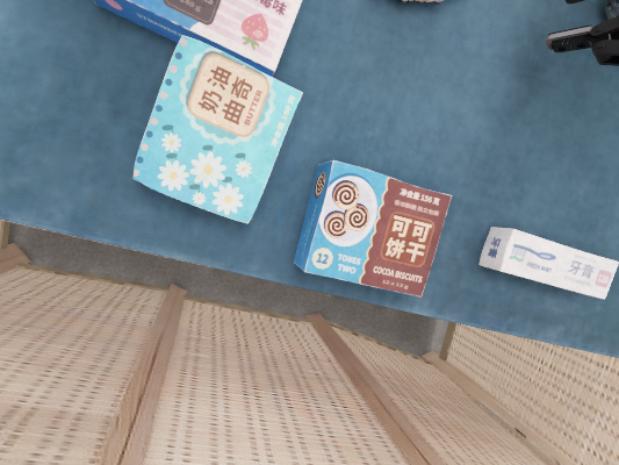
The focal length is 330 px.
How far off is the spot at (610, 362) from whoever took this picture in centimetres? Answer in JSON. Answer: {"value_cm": 89.1}
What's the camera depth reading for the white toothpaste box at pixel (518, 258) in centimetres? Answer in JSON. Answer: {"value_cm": 49.9}
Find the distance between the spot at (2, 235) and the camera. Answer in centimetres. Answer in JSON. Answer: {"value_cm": 85.8}
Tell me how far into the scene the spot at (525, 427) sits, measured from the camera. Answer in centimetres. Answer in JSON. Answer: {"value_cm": 101.6}
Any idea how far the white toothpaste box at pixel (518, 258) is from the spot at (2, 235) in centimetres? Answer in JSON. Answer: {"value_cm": 124.0}
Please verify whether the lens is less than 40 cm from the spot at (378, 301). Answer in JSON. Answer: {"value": false}
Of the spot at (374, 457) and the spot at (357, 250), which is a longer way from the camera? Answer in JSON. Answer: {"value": "spot at (374, 457)"}
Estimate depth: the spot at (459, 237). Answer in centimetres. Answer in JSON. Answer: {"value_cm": 51.5}
